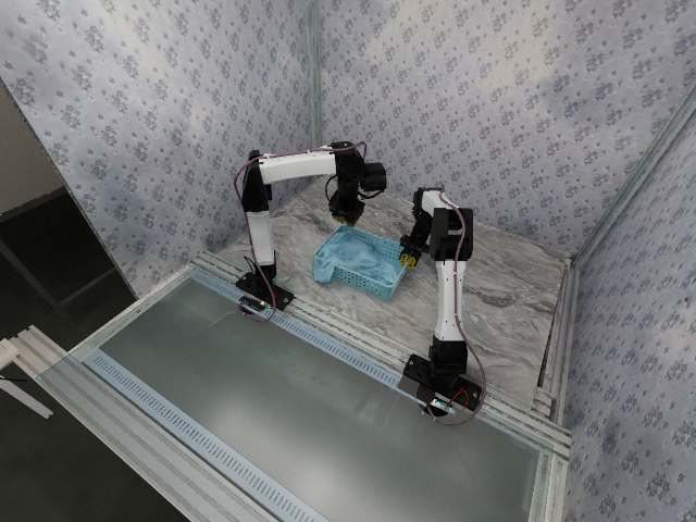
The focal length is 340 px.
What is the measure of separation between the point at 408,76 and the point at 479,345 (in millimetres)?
978

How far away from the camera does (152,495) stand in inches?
53.31

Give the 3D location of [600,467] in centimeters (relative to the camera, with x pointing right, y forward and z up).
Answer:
(48.6, 64.9, -39.6)

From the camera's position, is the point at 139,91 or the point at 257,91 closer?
the point at 139,91

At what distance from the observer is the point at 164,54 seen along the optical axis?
34.36 inches

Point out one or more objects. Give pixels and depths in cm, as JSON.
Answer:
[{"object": "light blue plastic basket", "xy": [344, 276], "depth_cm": 112.0}]

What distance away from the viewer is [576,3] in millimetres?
918

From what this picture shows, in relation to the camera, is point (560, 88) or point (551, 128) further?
point (551, 128)

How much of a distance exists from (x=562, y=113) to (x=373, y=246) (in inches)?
29.15

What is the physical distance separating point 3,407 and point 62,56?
1751 mm

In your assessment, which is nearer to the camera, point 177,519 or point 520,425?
point 520,425

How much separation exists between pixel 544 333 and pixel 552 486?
0.427 meters

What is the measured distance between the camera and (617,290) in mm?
915

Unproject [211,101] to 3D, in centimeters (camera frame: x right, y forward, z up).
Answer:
(-42.1, 104.2, 49.2)

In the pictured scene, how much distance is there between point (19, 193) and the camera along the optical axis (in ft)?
4.834

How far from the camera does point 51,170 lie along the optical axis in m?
1.548

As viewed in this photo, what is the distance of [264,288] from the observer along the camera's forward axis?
1.071m

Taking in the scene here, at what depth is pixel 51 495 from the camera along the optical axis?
1.345 meters
